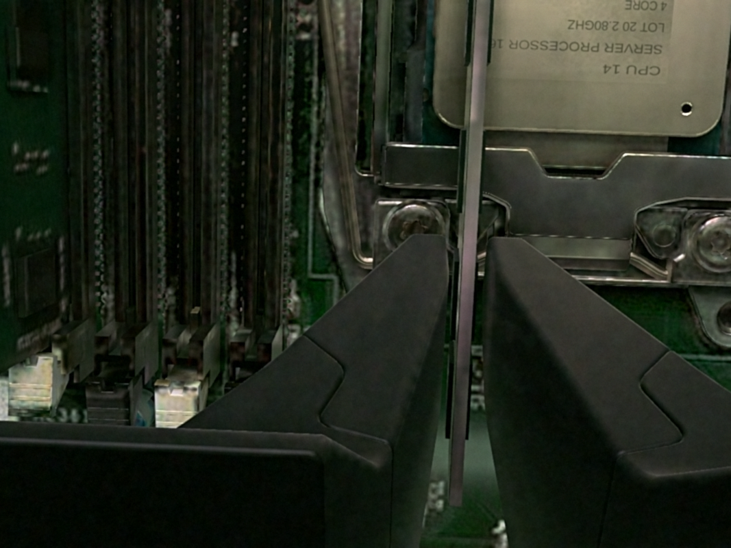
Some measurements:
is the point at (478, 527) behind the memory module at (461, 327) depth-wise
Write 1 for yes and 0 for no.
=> 1
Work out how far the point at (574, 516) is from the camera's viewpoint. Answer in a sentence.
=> The depth is 0.069 m.
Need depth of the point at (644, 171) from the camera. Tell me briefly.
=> 0.134 m or so.
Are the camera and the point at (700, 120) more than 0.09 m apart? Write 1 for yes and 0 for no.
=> 1
